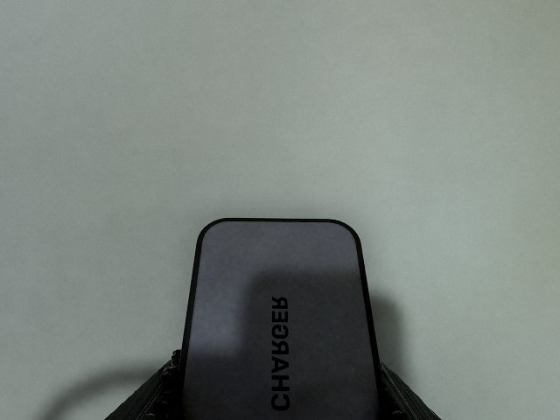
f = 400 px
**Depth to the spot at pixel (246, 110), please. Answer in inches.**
5.4 inches

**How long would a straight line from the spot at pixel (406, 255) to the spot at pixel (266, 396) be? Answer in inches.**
2.7 inches

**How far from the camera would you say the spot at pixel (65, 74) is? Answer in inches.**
5.6 inches

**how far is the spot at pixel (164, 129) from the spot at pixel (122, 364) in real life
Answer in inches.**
3.1 inches

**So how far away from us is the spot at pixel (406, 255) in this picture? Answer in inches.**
5.0 inches

